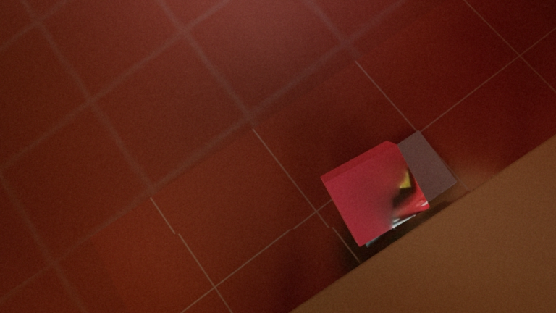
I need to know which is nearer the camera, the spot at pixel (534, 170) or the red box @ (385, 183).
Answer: The spot at pixel (534, 170).
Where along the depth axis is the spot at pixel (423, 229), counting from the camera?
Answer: 670 mm.
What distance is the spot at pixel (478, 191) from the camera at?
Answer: 671 mm.
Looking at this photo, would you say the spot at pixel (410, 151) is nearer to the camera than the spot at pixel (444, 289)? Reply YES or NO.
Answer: NO.
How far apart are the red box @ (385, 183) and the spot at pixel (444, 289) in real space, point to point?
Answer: 673 mm.
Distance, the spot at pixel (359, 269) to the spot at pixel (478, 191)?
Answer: 154 mm.
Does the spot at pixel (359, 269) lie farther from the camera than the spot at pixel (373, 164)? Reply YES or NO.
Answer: NO.
